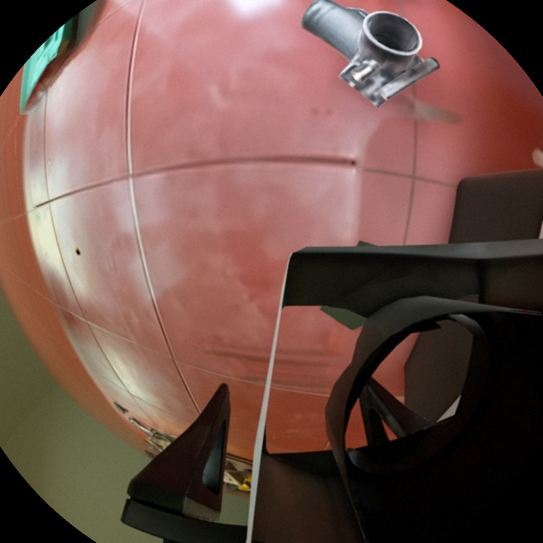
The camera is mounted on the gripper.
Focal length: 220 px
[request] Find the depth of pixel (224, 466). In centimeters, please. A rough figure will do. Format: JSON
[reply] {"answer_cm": 8}
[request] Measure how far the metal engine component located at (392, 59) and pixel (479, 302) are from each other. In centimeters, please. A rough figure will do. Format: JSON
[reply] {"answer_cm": 13}
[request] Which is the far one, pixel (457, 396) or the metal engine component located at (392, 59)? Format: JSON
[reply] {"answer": "pixel (457, 396)"}
